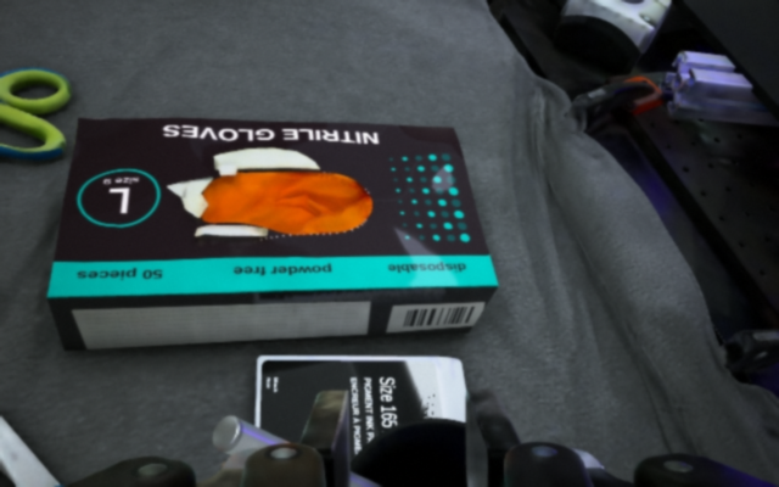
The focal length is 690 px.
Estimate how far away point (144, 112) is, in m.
0.503
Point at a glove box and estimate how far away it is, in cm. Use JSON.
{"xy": [255, 217], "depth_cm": 39.4}
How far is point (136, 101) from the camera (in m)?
0.508
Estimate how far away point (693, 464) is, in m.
0.100
